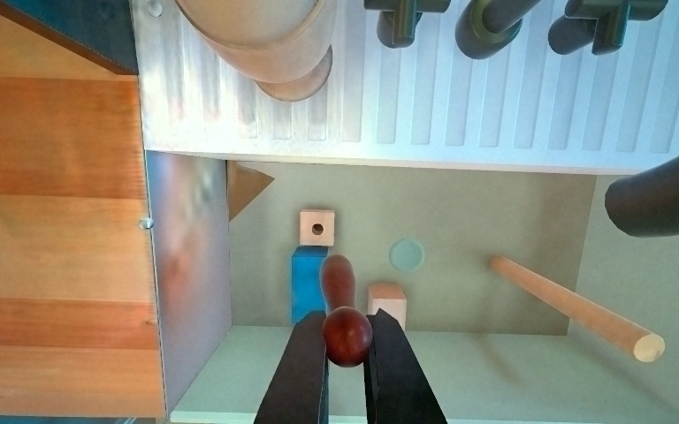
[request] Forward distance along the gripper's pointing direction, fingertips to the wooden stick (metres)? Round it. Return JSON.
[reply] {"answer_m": 0.05}
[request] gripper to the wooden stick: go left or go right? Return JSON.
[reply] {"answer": "right"}
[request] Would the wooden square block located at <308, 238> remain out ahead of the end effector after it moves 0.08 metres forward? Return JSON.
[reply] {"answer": true}
